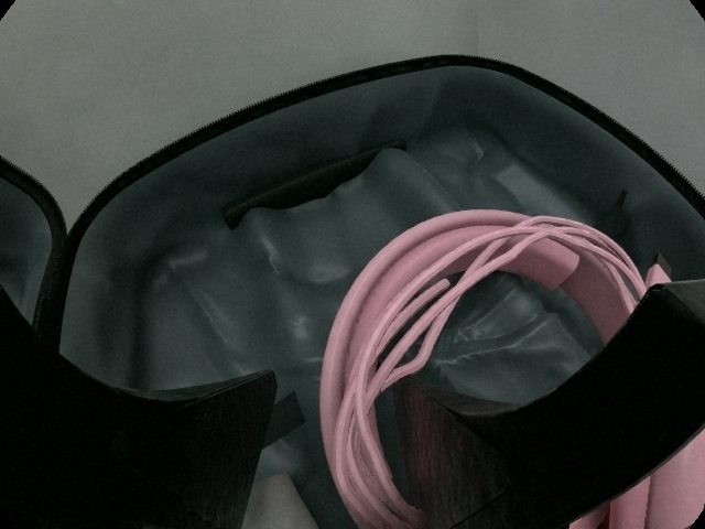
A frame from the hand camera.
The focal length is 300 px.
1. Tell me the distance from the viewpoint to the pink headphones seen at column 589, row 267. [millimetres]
Close to 129mm.
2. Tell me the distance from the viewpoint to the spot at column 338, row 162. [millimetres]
Close to 239mm.
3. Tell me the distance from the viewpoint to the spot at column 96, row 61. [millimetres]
Close to 154mm.
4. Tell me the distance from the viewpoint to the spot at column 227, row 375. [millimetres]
Close to 172mm.
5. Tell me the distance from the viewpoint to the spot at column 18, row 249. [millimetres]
Close to 130mm.
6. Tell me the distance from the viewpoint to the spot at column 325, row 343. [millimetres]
Close to 159mm.
